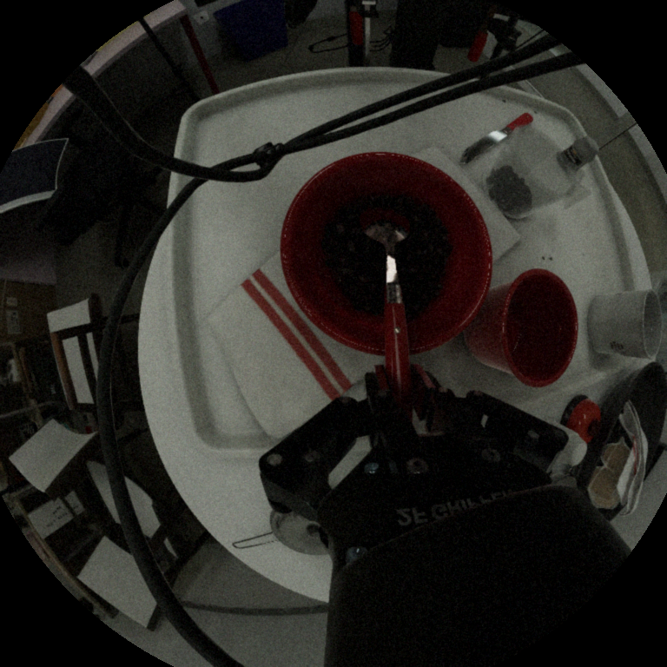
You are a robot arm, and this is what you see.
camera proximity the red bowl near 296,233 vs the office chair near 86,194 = red bowl
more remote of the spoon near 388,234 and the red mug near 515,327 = red mug
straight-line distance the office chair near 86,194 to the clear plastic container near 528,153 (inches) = 48.5
